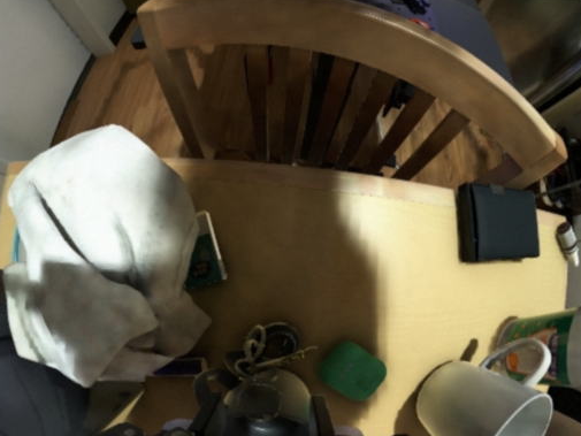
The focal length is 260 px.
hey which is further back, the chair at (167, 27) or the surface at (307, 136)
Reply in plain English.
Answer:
I'd go with the surface at (307, 136).
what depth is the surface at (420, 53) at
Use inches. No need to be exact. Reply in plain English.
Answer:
It's about 7 in away.
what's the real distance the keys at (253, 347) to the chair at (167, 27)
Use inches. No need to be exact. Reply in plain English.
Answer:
Estimated: 12 in.
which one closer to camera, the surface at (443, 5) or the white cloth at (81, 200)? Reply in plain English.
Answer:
the white cloth at (81, 200)
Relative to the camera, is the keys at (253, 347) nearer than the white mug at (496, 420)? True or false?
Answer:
false
